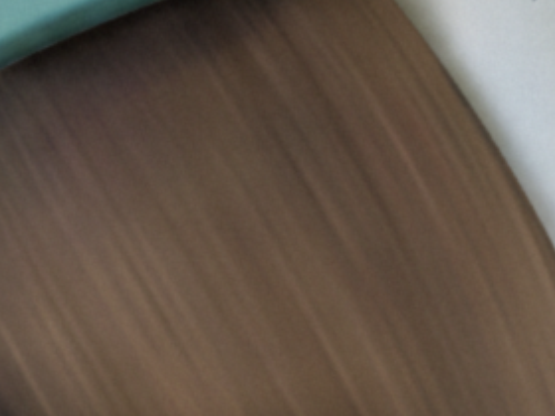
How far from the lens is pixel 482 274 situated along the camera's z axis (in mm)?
123

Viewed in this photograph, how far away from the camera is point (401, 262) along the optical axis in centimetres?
12.1

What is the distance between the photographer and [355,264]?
12.0cm

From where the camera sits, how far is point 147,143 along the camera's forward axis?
121 millimetres

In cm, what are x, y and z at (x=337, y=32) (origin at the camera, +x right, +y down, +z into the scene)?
(1.5, -4.4, 13.1)

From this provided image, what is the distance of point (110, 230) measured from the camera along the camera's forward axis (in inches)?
4.56

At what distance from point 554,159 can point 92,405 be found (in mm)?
128

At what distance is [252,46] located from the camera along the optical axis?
12.8 centimetres

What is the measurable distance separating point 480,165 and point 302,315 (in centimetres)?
5.7

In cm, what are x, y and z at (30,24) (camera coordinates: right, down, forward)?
(-5.6, -4.4, 11.4)

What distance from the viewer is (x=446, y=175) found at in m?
0.127

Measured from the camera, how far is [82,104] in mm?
121

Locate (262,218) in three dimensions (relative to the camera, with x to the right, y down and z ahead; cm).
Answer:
(-0.3, 0.2, 12.0)

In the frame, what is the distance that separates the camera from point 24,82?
121 millimetres
